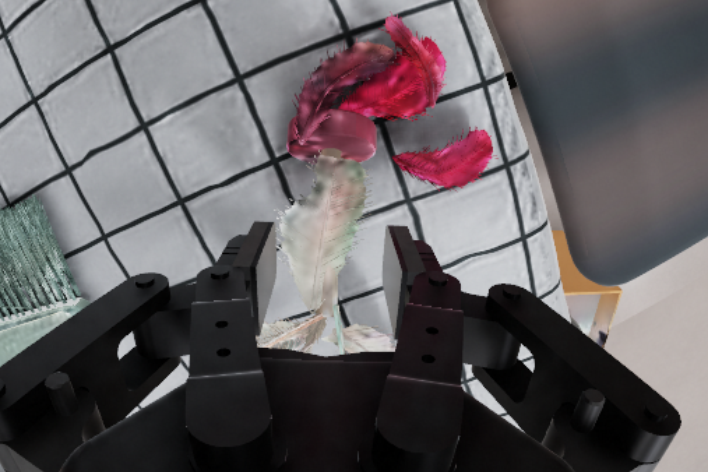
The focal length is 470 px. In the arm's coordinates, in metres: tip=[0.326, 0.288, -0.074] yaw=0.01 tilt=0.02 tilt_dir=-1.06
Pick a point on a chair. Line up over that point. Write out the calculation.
Chair: pixel (637, 28)
Going straight down, the gripper lands at: (329, 232)
Offset right in the image ≈ 0.312 m
Offset up in the image ≈ 0.122 m
Image right, in the arm's axes = (cos(yaw), sin(yaw)) = (cos(0.01), sin(0.01)) = (1.000, 0.010)
Image up, in the arm's axes = (-sin(yaw), cos(yaw)) = (-0.010, 1.000)
Move = offset right × image right + offset up × image up = 0.312 × (1.000, 0.010) + 0.122 × (-0.010, 1.000) = (0.311, 0.125) m
New position = tip + move = (0.326, 0.288) + (0.311, 0.125) = (0.637, 0.413) m
Length of the move = √(0.311² + 0.125²) = 0.335 m
Lined up before moving (within 0.02 m)? 0.335 ≥ 0.02, so no
